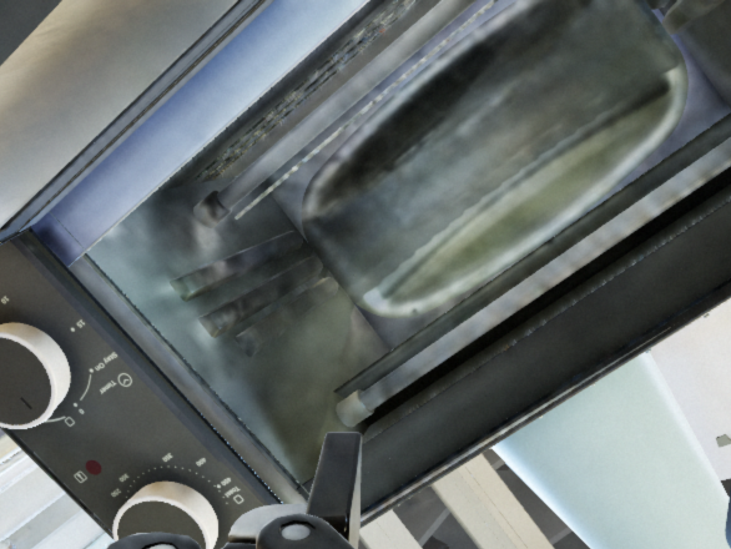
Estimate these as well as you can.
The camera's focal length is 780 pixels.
Which way to the surface at (730,41) from the tool tip, left or right?
right
Fingertip proximity: the surface at (177,140) or the surface at (84,409)?
surface at (177,140)
